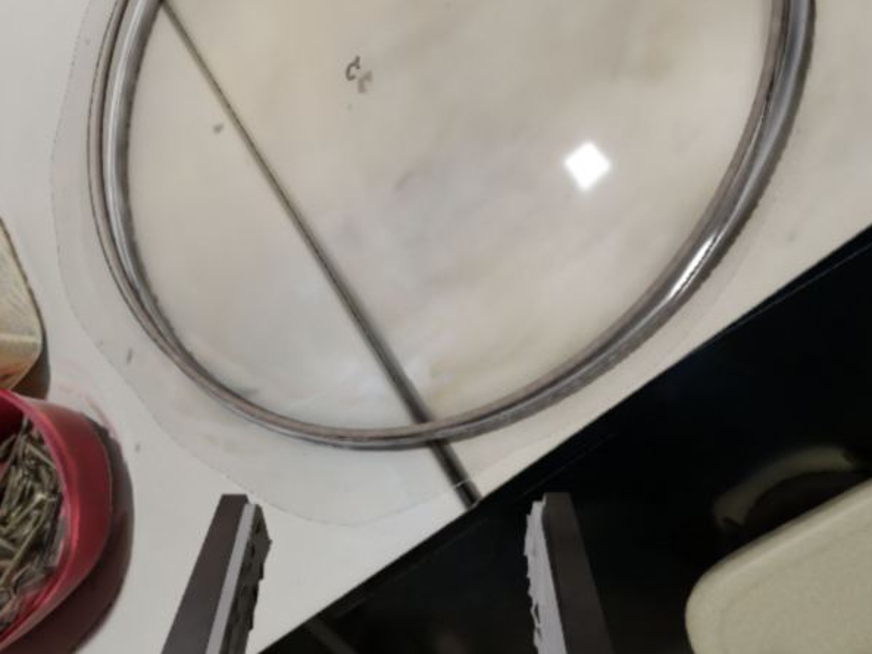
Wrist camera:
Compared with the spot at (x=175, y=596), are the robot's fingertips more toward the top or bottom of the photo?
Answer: Top.
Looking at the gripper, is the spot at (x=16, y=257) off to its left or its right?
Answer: Left.
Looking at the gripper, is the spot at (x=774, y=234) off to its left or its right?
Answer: Right.
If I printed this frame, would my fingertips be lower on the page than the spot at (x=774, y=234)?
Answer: Yes.
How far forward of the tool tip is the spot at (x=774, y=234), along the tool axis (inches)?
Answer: 5.7 inches.
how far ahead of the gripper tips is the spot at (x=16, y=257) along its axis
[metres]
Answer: 0.300 metres.
